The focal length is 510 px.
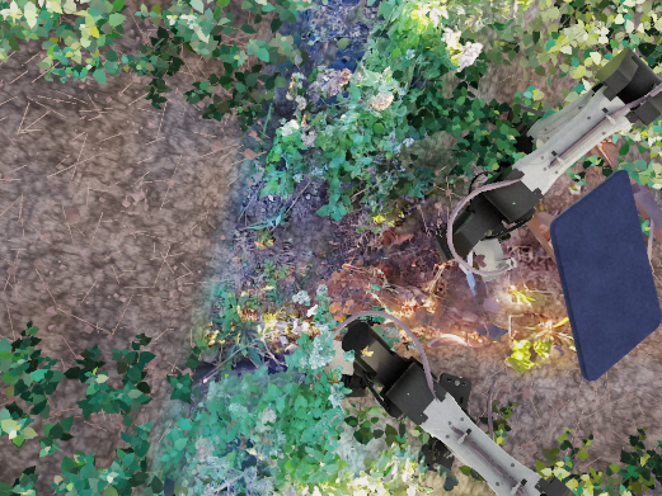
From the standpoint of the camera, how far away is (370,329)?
0.81m

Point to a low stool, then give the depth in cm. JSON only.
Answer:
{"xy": [601, 270], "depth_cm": 90.0}

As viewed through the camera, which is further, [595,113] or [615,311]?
[615,311]

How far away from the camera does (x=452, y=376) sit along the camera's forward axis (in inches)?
43.02

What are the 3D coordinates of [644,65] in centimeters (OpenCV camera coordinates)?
(47.5, -27.7, 74.6)

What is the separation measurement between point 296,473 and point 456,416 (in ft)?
0.89

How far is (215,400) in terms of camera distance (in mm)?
862

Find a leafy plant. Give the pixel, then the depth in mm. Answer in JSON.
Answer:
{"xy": [130, 458], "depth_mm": 879}

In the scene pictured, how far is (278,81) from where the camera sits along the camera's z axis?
3.442 feet

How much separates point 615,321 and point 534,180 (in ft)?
1.05

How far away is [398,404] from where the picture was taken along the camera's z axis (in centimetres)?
76.4

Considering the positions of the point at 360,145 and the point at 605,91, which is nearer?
the point at 605,91

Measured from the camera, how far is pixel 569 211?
2.953 feet

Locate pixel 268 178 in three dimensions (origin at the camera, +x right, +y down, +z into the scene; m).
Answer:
(-0.110, -0.124, 0.904)

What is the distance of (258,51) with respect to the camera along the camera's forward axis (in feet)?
3.01

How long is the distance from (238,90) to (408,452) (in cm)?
73.9

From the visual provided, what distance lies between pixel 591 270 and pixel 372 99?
0.49m

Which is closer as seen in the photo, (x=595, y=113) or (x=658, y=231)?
(x=595, y=113)

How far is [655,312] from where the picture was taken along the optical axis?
906 mm
